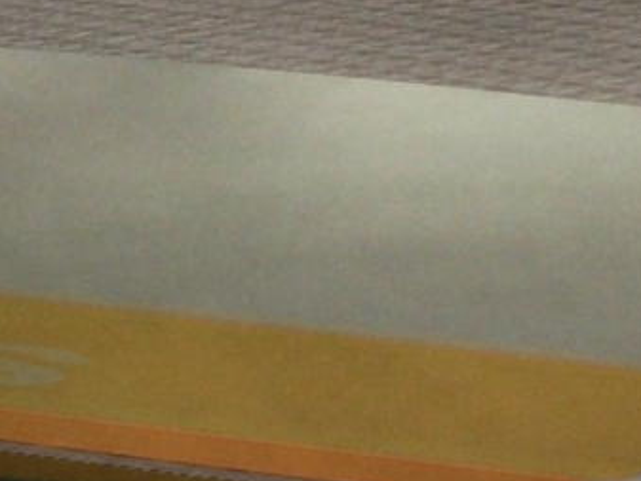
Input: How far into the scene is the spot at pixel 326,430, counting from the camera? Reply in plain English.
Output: Around 505 millimetres.
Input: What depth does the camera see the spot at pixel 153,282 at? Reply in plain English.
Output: It's about 564 millimetres away.
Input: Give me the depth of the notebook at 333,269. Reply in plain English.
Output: Estimated at 566 millimetres.
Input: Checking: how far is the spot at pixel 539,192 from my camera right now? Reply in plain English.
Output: I'd estimate 593 millimetres.
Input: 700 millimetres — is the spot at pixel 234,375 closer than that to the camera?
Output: Yep
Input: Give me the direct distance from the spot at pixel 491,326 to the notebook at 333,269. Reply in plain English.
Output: Best guess: 32 millimetres.
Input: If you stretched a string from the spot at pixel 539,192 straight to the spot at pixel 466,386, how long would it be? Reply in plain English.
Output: Close to 79 millimetres.
